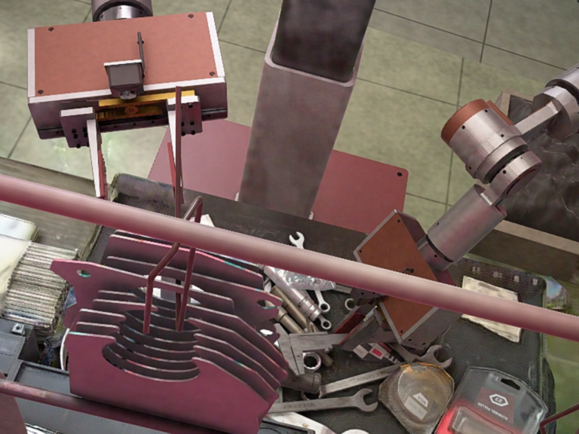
As far as I can tell, the steel caliper @ (288, 349) is 94 cm from the camera.
Out of the slim combination wrench @ (353, 401) and point (80, 18), the one further from the camera is point (80, 18).
Out of the long metal rod @ (283, 258) and the round clear package @ (403, 393), the one further from the camera is the round clear package.
